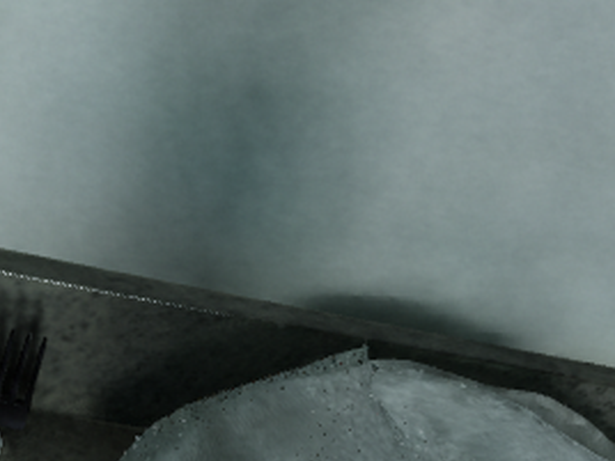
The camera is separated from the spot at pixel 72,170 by one hundred ten centimetres.
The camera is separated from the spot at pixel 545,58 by one hundred nine centimetres.
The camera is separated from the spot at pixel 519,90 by one hundred ten centimetres.
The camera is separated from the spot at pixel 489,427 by one hundred six centimetres.
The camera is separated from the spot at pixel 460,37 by one hundred eight centimetres.
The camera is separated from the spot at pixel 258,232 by one hundred thirteen centimetres.
